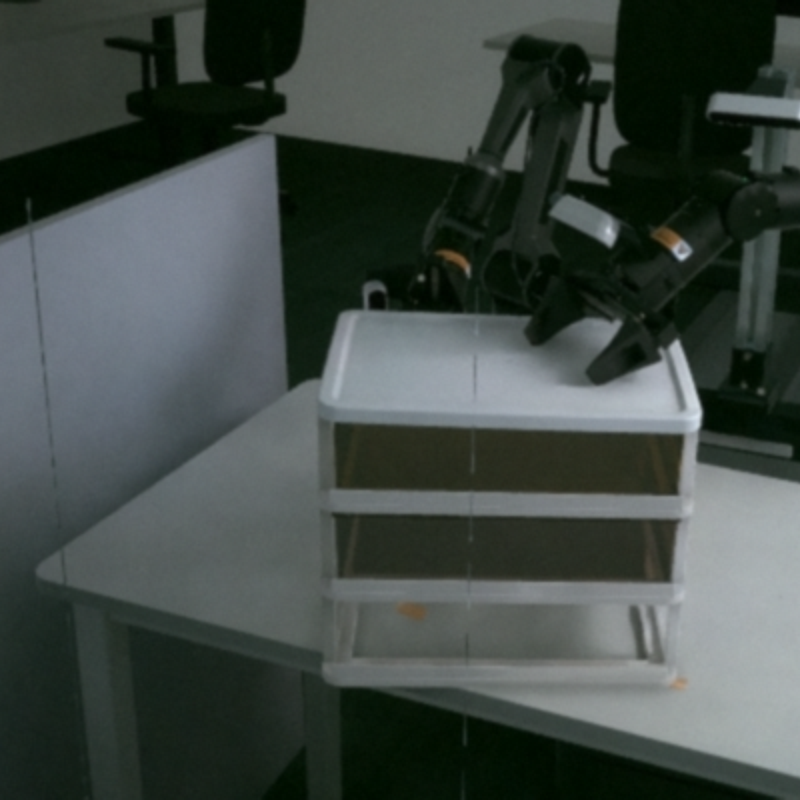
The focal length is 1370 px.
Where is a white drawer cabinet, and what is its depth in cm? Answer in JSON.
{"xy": [547, 487], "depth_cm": 122.4}
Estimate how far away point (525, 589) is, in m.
1.26
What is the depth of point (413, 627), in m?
1.39
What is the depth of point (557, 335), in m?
1.37
